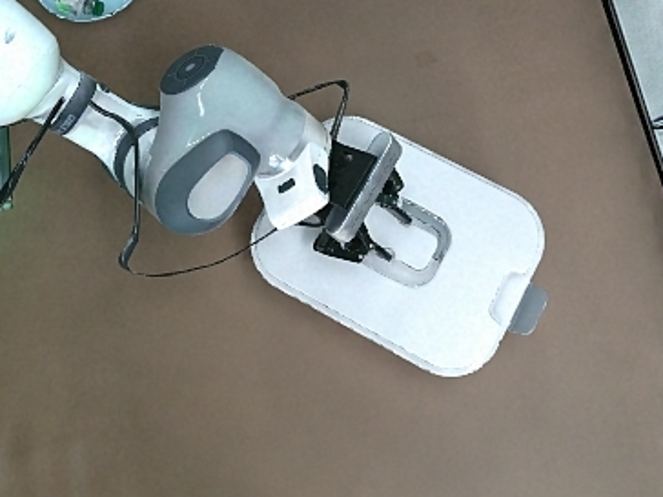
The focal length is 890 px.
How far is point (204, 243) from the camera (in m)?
1.26
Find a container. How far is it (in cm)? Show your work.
Position in the image: (529, 308)
Opposite edges: (518, 332), (540, 287)
Size in pixels = √((540 − 518)² + (332 − 287)²) = 50 px
True size ≈ 6.1 cm
Depth = focal length × true size / size in pixels = 890 × 6.1 / 50 = 108.6 cm
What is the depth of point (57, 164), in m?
1.31
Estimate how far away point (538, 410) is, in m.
1.16
